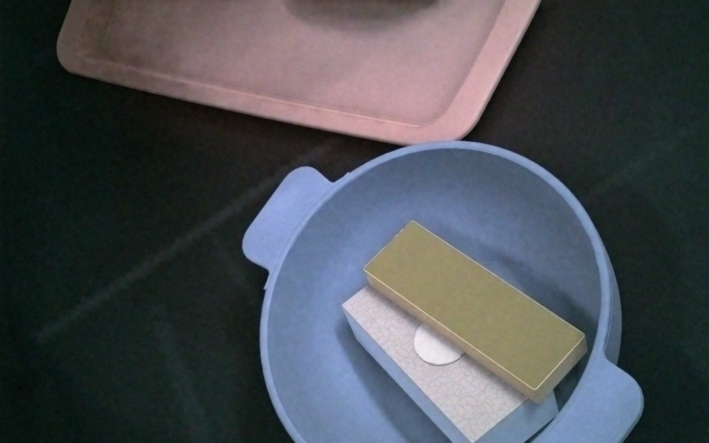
Estimate how far the spot at pixel (x=683, y=405) lies from the spot at pixel (x=235, y=319) in the physical scene.
(A) 57.4 cm
(B) 31.9 cm
(C) 17.7 cm
Answer:
(C)
Would you say the spot at pixel (x=235, y=319) is behind the spot at pixel (x=683, y=405), depth-wise, from the camera's view?
(A) No
(B) Yes
Answer:
(B)
Report the depth value at the spot at pixel (x=237, y=69).
(A) 34.6 cm
(B) 58.9 cm
Answer:
(B)
What depth does the camera see the spot at pixel (x=444, y=177) at?
(A) 24.2 cm
(B) 48.5 cm
Answer:
(B)
Looking at this photo, what's the depth of the spot at pixel (x=320, y=185)?
(A) 168.6 cm
(B) 111.2 cm
(C) 73.4 cm
(D) 48.4 cm
Answer:
(D)
